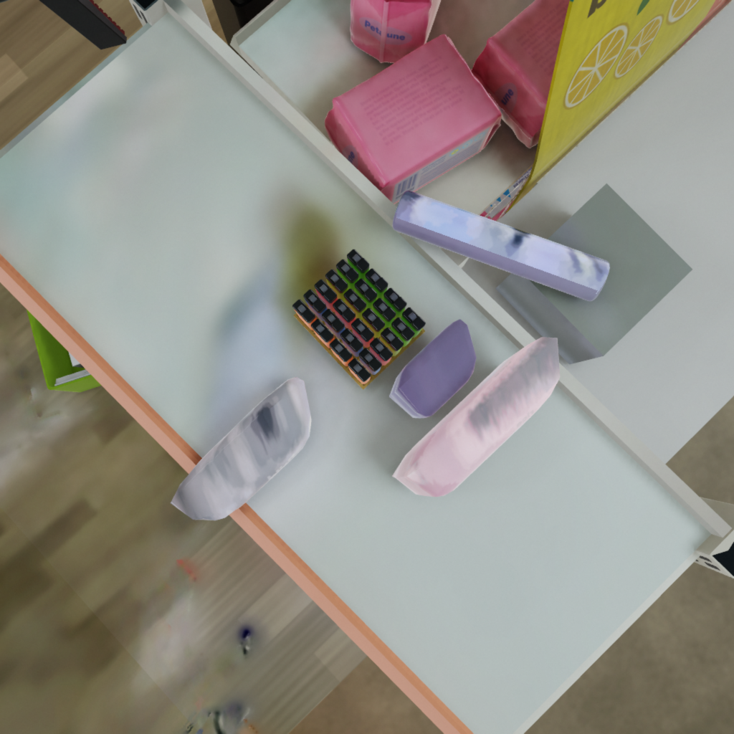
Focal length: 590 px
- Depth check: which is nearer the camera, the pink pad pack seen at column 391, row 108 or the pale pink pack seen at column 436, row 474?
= pale pink pack
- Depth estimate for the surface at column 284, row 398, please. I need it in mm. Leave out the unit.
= 509
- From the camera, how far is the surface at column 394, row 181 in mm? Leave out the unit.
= 545
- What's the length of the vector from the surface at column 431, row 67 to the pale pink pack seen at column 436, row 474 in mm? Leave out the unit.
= 375
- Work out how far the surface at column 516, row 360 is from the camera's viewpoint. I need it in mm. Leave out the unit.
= 467
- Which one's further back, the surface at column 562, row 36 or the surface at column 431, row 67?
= surface at column 431, row 67
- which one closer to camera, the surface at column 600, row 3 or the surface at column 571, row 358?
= surface at column 600, row 3
